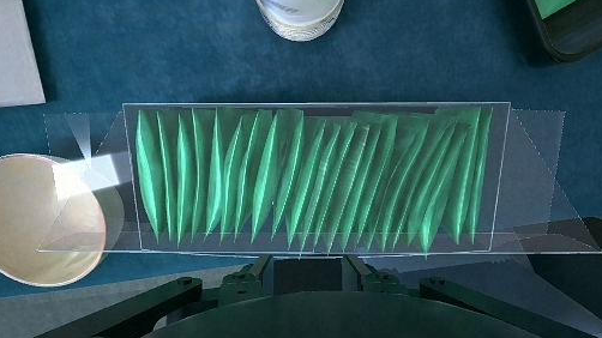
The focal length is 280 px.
Q1. Not the pixel distance, the real one: how far is point <331, 279> from the box at <347, 188>?
(A) 1250 mm
(B) 589 mm
(C) 278 mm
A1. C

Q2. What is the Euclidean distance between point <205, 257> and point <58, 7>?
(A) 580 mm
(B) 265 mm
A2. B

Q3. What is the distance between the camera and point <152, 319>?
(A) 36 mm
(B) 80 mm
A3. B

Q4. Work out whether point <338, 284> or the box at <347, 188> is the more distant one.
(A) point <338, 284>
(B) the box at <347, 188>
A4. A

Q5. Point <152, 319> is how far from point <338, 284>?
(A) 204 mm
(B) 320 mm
A5. B

